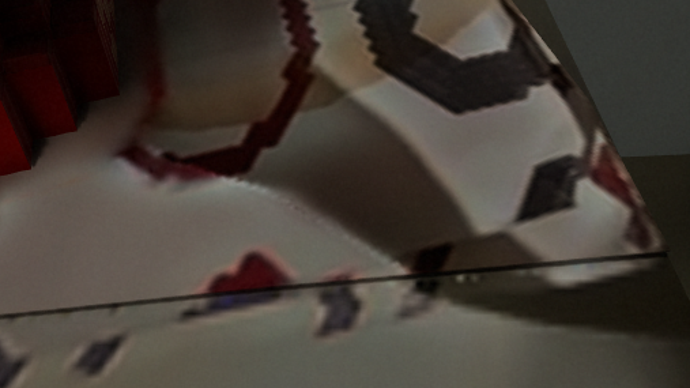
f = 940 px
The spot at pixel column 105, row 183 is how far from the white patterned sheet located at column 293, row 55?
Roughly 1.5in in a straight line.
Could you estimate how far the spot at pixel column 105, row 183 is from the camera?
It's about 5.6in away.
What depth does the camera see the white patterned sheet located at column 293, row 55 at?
6.3in or so.
